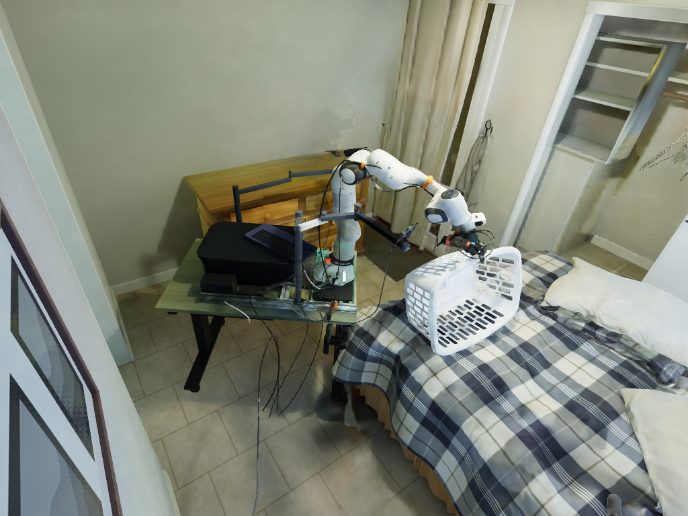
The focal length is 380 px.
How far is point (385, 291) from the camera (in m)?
3.178
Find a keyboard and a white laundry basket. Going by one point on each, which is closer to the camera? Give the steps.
Keyboard: at (276, 236), depth: about 203.5 cm
White laundry basket: at (451, 271), depth: about 158.1 cm
Depths: 158.1 < 203.5
Closer to the camera: white laundry basket
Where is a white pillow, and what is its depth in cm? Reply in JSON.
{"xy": [654, 324], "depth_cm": 170.0}
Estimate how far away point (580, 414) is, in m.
1.595
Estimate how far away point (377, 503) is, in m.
1.879
